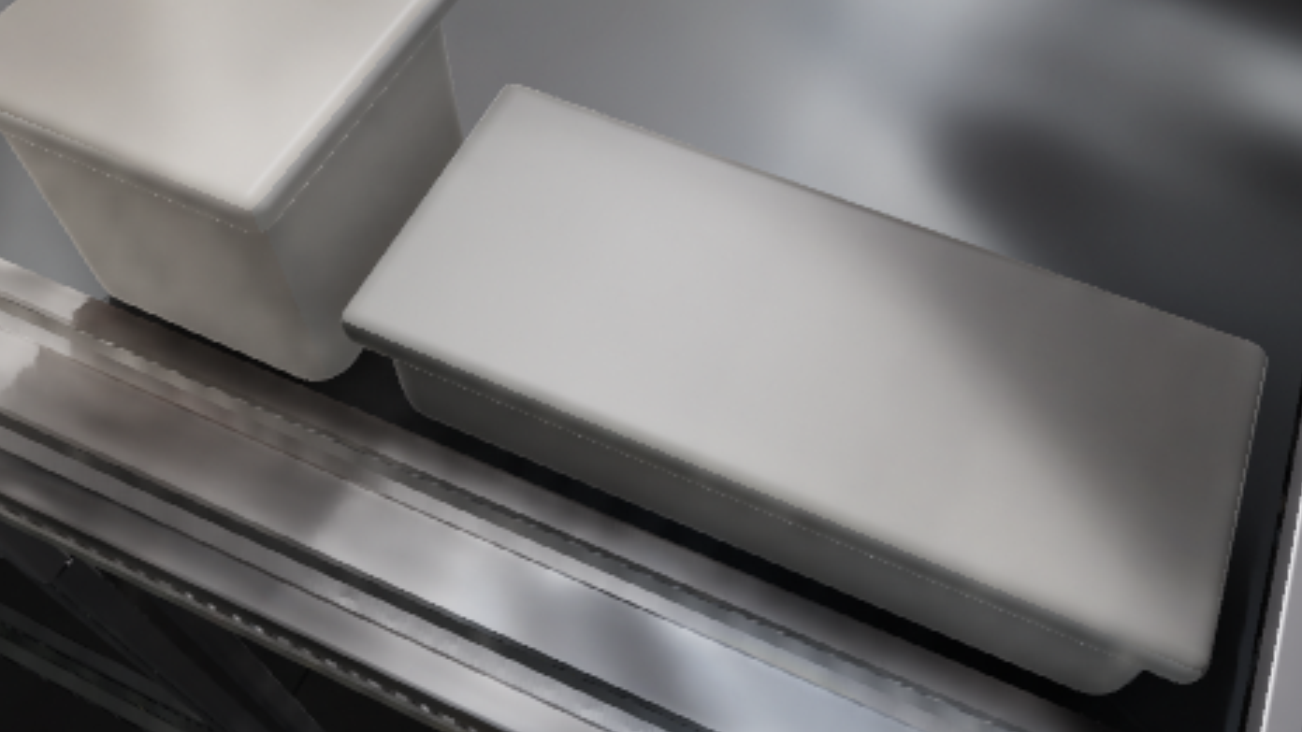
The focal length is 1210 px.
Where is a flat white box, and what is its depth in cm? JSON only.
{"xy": [635, 312], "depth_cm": 29.4}
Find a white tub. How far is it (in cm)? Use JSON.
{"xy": [251, 102], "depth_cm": 27.4}
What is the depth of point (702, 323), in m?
0.293
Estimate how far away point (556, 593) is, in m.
0.301
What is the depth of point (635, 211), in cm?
31.1
